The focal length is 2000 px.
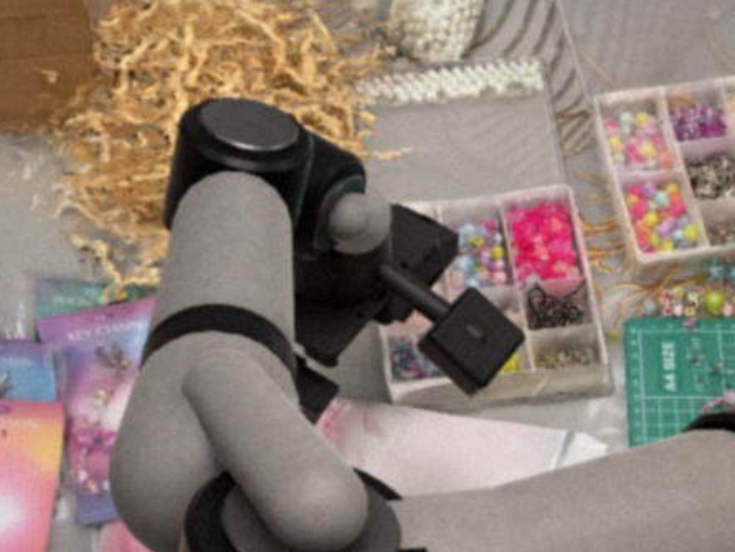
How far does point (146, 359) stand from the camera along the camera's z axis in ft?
2.618

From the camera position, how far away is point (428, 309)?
1.056 metres

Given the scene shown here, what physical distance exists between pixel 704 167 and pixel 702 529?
605 mm

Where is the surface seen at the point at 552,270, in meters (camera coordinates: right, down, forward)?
(0.117, -0.004, 1.266)

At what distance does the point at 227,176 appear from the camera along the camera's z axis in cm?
90.0

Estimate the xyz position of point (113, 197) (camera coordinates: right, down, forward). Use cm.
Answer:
(-16.9, -5.2, 133.4)

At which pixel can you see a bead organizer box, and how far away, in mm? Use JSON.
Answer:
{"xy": [646, 68], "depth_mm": 1385}

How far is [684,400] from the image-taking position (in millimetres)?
1223

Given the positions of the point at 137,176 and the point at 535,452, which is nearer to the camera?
the point at 535,452

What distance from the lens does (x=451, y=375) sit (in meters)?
1.056

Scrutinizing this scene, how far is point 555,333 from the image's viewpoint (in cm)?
123.1

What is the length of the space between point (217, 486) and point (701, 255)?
618mm

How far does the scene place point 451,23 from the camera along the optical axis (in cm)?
138.7

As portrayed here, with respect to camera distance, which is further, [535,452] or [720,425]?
[535,452]

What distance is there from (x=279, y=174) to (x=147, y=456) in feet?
0.711

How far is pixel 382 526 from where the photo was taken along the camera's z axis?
2.303 ft

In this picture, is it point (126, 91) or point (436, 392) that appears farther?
point (126, 91)

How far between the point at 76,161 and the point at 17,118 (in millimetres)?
59
